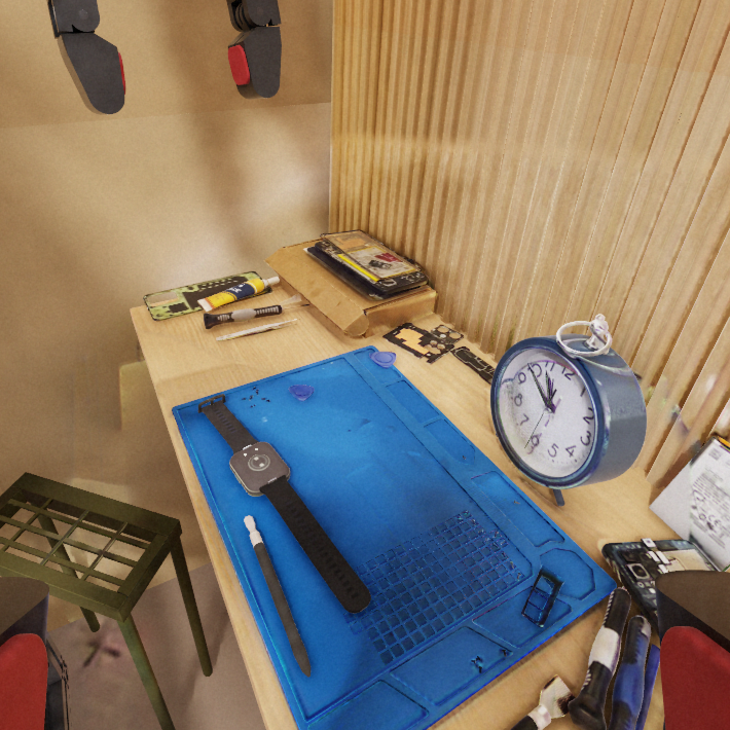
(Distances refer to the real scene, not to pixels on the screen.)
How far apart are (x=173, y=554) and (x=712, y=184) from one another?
775 millimetres

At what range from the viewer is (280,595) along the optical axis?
0.345 meters

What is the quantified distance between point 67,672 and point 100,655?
26.9 centimetres

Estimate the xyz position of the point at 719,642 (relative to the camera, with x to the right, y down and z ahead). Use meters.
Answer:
(0.049, 0.038, 0.078)

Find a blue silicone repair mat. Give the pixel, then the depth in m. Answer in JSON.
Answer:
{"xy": [358, 453], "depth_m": 0.455}

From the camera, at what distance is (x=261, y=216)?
775mm

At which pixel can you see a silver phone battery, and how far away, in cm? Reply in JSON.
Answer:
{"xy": [720, 510], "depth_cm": 38.7}

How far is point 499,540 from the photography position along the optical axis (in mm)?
398

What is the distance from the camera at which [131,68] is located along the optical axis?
1.901ft

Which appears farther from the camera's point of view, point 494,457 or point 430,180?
point 430,180

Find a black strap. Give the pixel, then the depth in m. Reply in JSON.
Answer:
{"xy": [299, 520], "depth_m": 0.390}

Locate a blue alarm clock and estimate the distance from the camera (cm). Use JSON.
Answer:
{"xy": [594, 432], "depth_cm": 36.8}

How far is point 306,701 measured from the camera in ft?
1.008

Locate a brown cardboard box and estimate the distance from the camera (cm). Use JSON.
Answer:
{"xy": [411, 303], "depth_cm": 61.4}

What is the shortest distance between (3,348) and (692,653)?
2.705 ft

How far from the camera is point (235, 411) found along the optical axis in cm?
48.8

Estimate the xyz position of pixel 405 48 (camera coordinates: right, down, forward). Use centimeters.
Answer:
(4.5, -35.9, 55.5)

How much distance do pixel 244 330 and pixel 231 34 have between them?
38.1 centimetres

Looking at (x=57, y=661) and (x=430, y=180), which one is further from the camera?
(x=57, y=661)

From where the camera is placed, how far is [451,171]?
55.9 cm

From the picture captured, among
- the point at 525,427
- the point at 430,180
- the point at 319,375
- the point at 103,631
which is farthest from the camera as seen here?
the point at 103,631

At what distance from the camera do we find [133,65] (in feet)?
1.899
